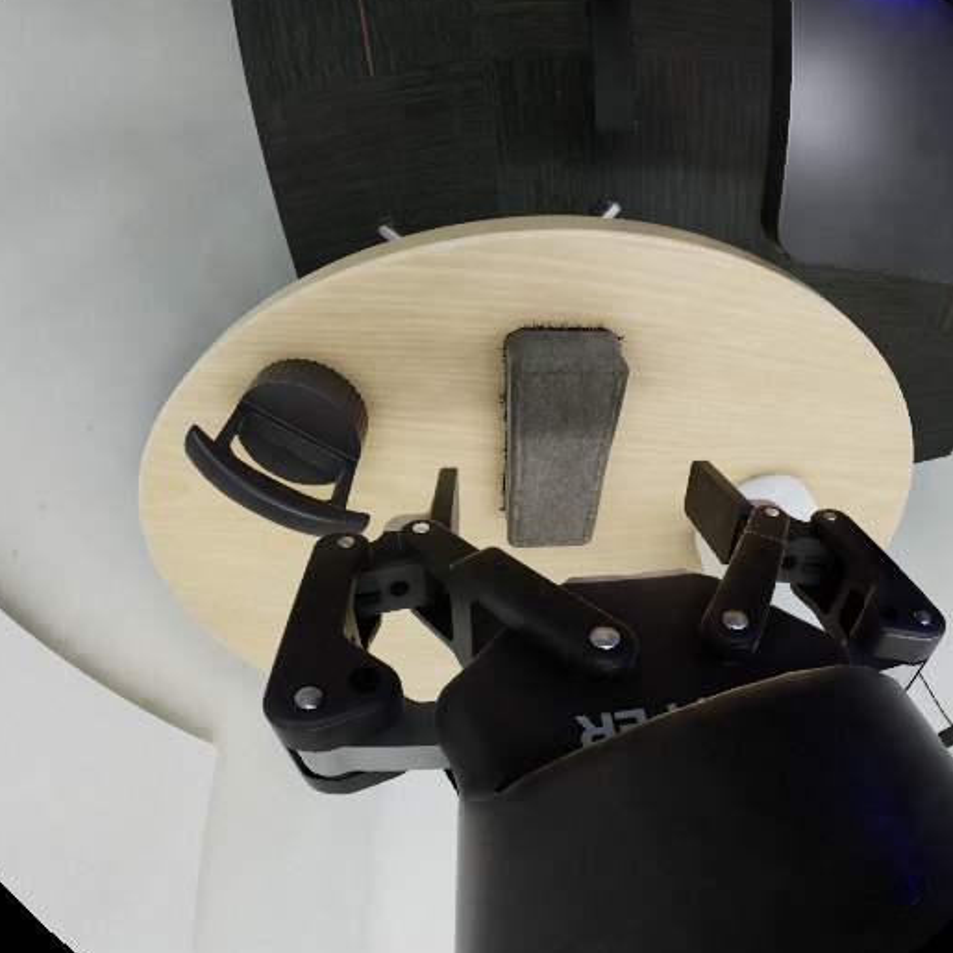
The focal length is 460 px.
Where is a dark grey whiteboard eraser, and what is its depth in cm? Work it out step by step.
Location: (554, 450)
Endpoints: (505, 435), (615, 431)
Span in pixels = sqrt((615 - 505)^2 + (435 - 431)^2) = 110 px
Physical span: about 5.4 cm
Depth = focal length * physical span / span in pixels = 460 * 5.4 / 110 = 22.6 cm
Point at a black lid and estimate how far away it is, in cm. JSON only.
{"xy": [324, 428], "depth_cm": 20.9}
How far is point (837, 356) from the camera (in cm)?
20.8
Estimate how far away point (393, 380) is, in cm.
21.9
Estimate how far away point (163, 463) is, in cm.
25.6
